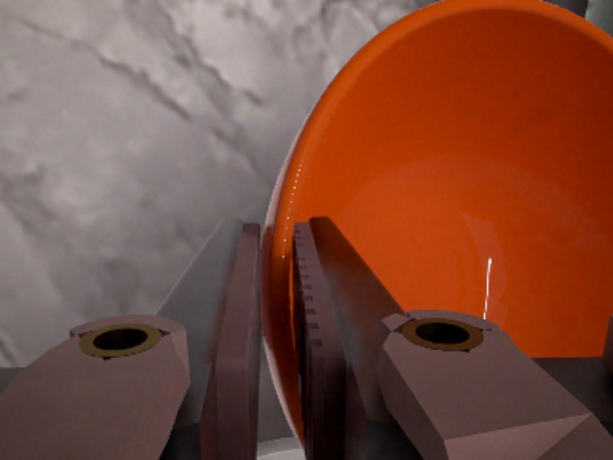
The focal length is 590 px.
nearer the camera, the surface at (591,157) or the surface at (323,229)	surface at (323,229)
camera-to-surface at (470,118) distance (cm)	15.1
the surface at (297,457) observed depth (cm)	17.2
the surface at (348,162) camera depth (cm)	14.3
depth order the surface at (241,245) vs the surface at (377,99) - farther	surface at (377,99)
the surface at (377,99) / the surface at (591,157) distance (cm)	6.0
